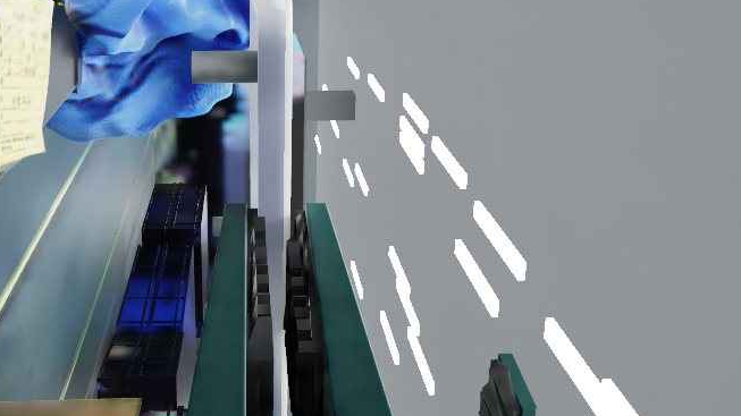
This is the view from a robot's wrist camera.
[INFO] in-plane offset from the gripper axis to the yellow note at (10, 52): Left: 14.7 centimeters, down: 6.5 centimeters.
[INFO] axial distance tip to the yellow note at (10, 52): 34.1 centimeters.
